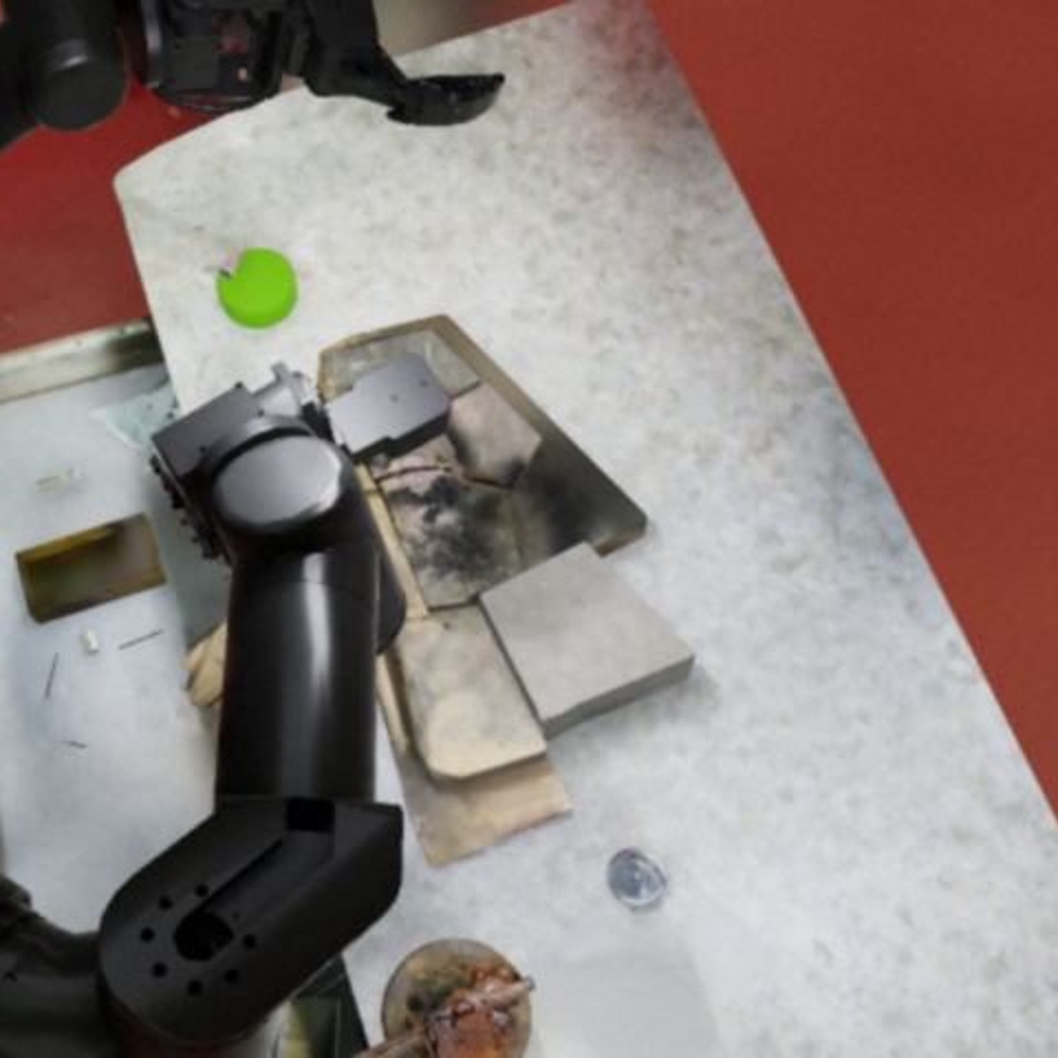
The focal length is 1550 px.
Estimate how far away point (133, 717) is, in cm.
134.6
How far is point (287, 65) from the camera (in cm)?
114.8
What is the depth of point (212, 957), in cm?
58.8
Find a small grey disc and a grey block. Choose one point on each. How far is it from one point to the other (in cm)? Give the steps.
Small grey disc: pixel (646, 880), depth ≈ 103.4 cm
Grey block: pixel (574, 657), depth ≈ 104.7 cm
Difference in the image plane ≈ 15.4 cm
Depth difference = 104.7 − 103.4 = 1.3 cm
Straight-line distance = √(difference in the image plane² + depth difference²) = √(15.4² + 1.3²) = 15.5 cm
